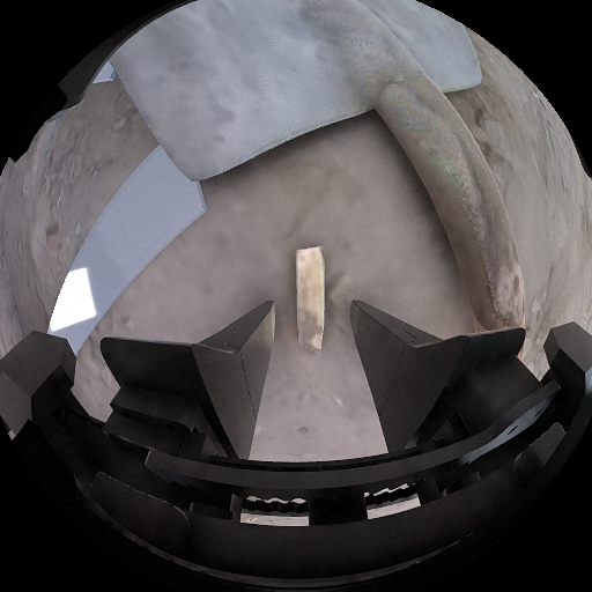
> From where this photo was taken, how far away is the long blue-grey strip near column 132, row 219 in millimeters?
93 mm
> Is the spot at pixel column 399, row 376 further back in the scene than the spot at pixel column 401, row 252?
no
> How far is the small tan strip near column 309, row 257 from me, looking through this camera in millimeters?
102 mm
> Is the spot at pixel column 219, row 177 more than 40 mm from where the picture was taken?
yes
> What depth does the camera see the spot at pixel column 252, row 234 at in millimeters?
103 mm
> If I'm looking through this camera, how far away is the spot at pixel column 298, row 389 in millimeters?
129 mm
